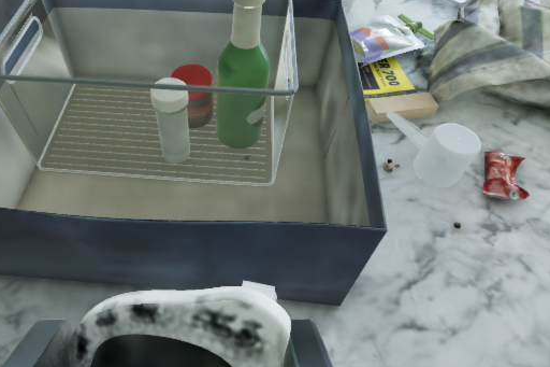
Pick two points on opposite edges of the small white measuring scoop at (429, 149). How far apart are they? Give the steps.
Real size ≈ 5.3 cm
Edges: (424, 180), (434, 129)
Size in pixels = sqrt((434 - 424)^2 + (180 - 129)^2) = 52 px
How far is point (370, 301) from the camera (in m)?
0.332
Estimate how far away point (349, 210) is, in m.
0.318
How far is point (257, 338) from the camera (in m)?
0.069
